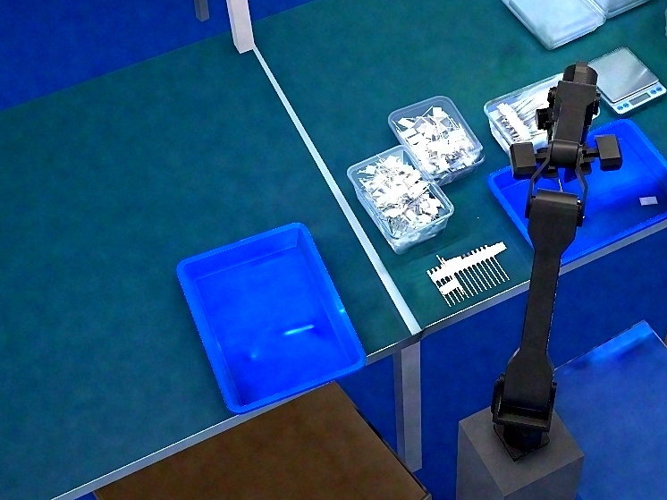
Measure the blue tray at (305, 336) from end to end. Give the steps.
True span: about 22.4 cm
Edge pixels: (202, 341), (336, 291)
Apparent span = sqrt((336 - 202)^2 + (341 - 291)^2) = 143 px
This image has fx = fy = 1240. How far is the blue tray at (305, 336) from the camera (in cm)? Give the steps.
Depth = focal length * true span / apparent span = 1240 * 22.4 / 143 = 194.2 cm
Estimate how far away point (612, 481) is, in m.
2.121
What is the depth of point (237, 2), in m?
2.260
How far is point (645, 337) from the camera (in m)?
2.297
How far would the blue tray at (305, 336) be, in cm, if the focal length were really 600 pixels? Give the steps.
Depth = focal length * true span / apparent span = 600 * 22.4 / 143 = 94.0 cm
